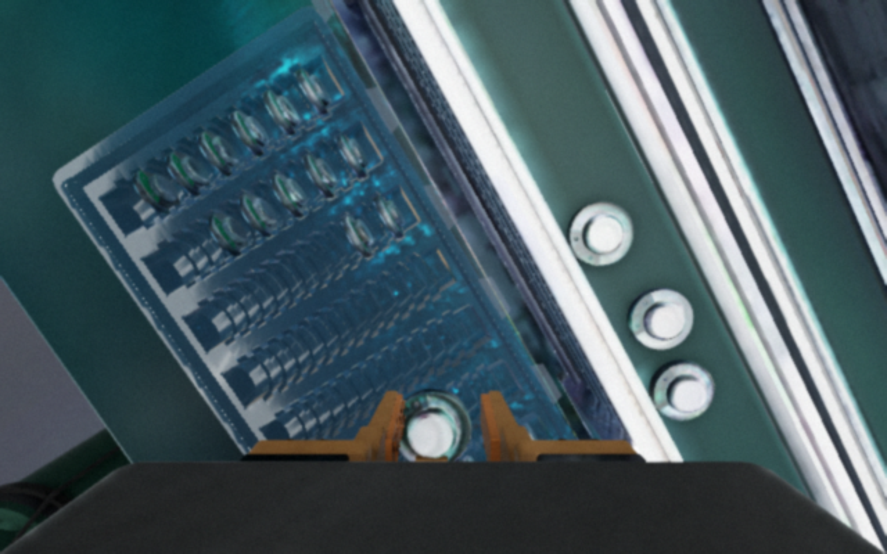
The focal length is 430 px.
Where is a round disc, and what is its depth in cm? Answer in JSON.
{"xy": [356, 154], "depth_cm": 28.4}
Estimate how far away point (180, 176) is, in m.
0.28
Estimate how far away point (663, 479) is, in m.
0.08
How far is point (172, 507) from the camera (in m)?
0.07
